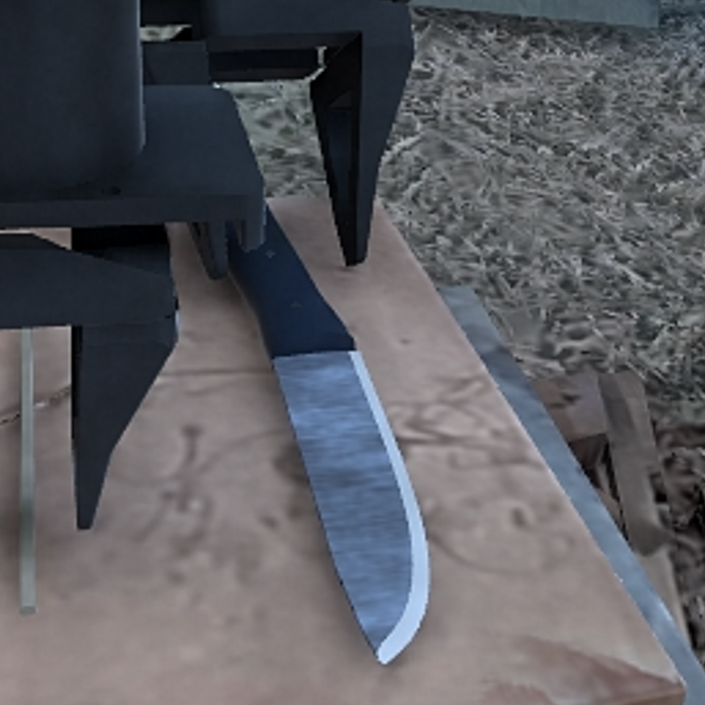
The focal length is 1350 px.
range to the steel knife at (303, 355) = 16.8 inches.
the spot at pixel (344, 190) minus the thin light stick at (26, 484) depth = 4.4 inches.
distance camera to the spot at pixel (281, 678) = 12.6 inches.
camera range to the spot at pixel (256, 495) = 14.9 inches.
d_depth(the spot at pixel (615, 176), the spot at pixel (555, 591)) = 22.4 inches.
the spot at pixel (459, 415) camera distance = 16.4 inches.
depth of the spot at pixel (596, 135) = 37.4 inches.
